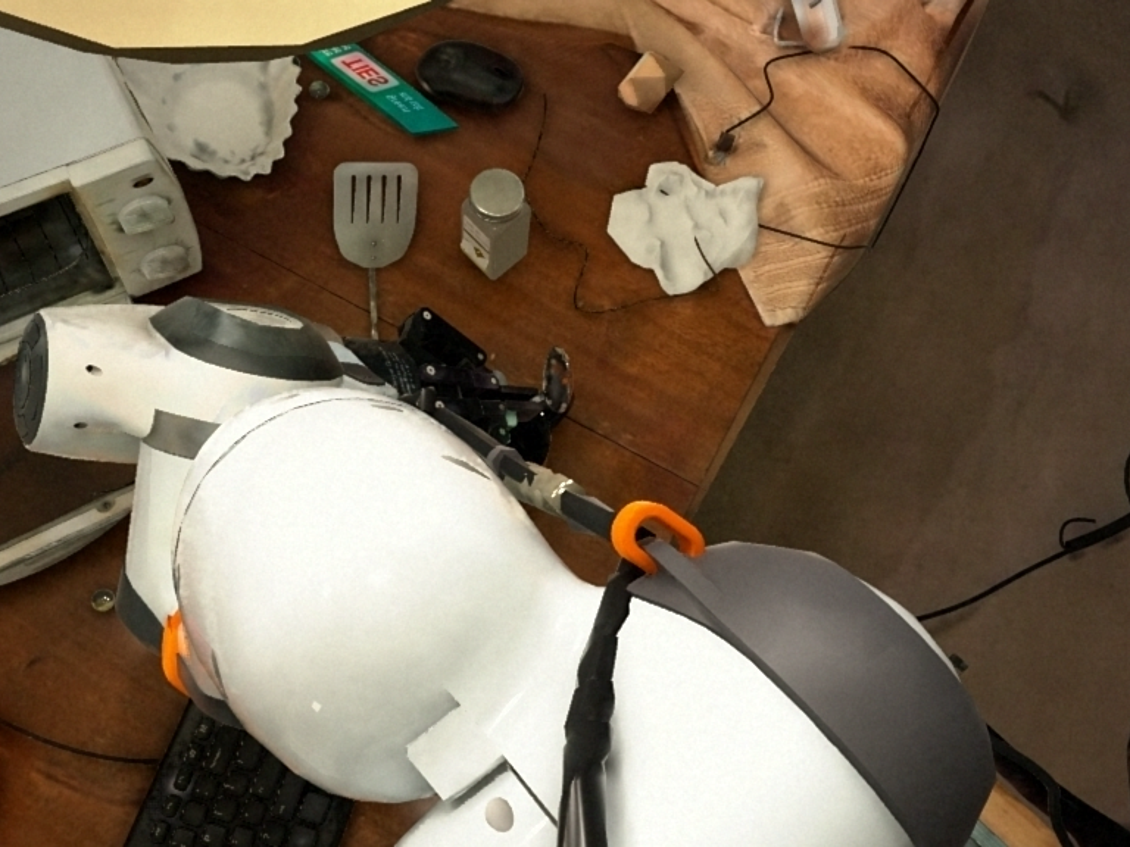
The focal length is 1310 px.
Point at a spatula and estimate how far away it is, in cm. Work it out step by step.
Location: (367, 243)
Edge pixels: (340, 250), (406, 250)
Size in pixels = 406 − 340 = 66 px
Actual size ≈ 5.5 cm
Depth = focal length × actual size / size in pixels = 1310 × 5.5 / 66 = 109.2 cm
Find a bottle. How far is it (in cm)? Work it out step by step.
Location: (505, 237)
Edge pixels: (462, 238), (528, 241)
Size in pixels = √((528 − 462)² + (241 − 238)²) = 66 px
Actual size ≈ 5.5 cm
Depth = focal length × actual size / size in pixels = 1310 × 5.5 / 66 = 109.2 cm
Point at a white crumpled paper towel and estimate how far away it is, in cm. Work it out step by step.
Location: (664, 237)
Edge pixels: (610, 216), (756, 244)
Size in pixels = √((756 − 610)² + (244 − 216)²) = 149 px
Actual size ≈ 12.9 cm
Depth = focal length × actual size / size in pixels = 1310 × 12.9 / 149 = 113.4 cm
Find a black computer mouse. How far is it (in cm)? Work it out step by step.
Location: (484, 77)
Edge pixels: (419, 58), (522, 92)
Size in pixels = √((522 − 419)² + (92 − 58)²) = 108 px
Actual size ≈ 9.6 cm
Depth = focal length × actual size / size in pixels = 1310 × 9.6 / 108 = 116.4 cm
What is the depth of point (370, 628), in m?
0.33
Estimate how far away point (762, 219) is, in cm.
116.8
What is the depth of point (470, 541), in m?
0.35
